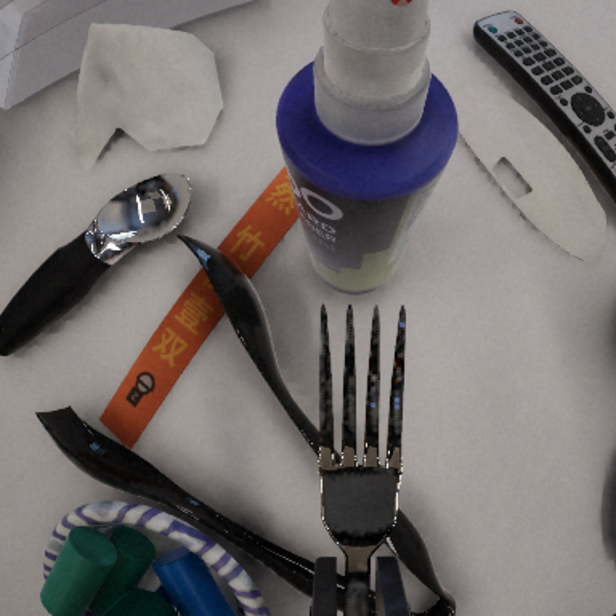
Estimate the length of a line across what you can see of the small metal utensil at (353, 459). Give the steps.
Actual span ≈ 2.4 cm
Edges: (317, 459), (402, 460)
Span in pixels = √((402 - 317)² + (460 - 459)²) = 85 px
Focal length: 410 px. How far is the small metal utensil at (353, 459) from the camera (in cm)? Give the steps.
Depth = focal length · actual span / span in pixels = 410 · 2.4 / 85 = 11.6 cm
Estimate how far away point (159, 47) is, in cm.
21.0
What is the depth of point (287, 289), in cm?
23.6
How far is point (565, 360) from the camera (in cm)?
22.8
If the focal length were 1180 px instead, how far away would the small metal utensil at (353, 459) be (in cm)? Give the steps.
Depth = focal length · actual span / span in pixels = 1180 · 2.4 / 85 = 33.3 cm
